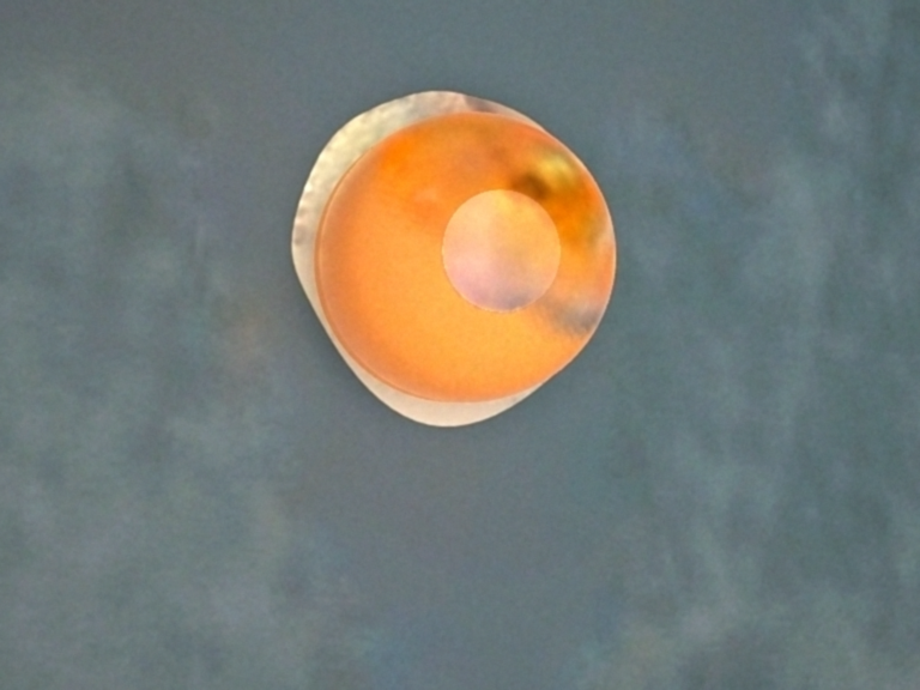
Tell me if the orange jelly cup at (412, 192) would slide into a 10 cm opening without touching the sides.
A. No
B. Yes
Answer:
B
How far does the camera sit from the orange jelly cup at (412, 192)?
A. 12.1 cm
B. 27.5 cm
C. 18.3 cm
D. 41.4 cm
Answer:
A
